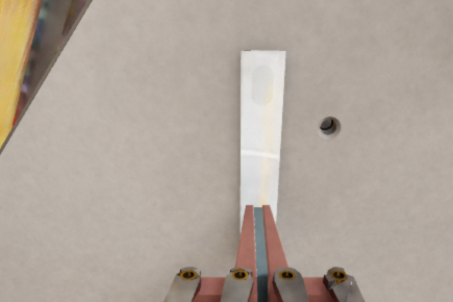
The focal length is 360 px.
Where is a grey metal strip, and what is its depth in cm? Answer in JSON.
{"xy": [271, 75], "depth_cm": 18.0}
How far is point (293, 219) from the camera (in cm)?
22.1
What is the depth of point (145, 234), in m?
0.226
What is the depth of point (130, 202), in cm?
21.6
